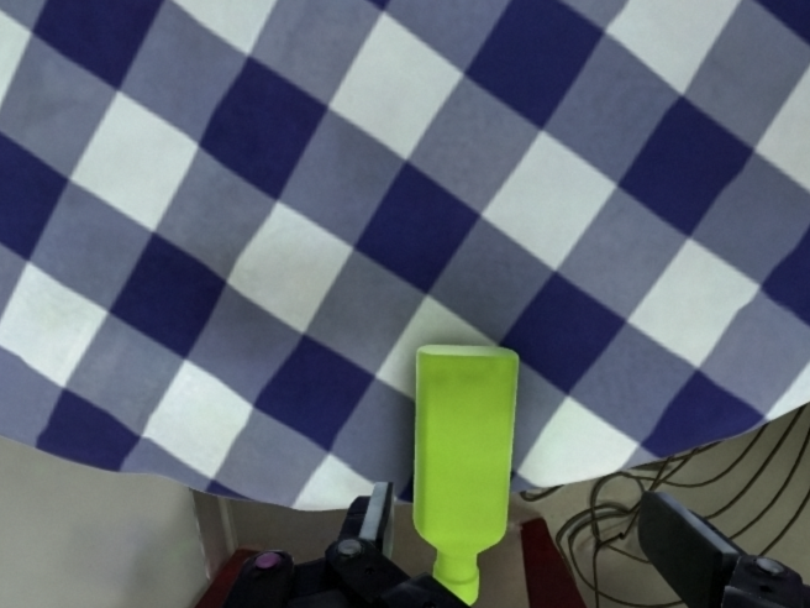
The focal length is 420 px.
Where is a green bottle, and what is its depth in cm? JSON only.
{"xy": [455, 514], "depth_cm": 17.6}
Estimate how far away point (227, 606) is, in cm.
8.4
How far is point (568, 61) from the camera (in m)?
0.173
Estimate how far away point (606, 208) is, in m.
0.182
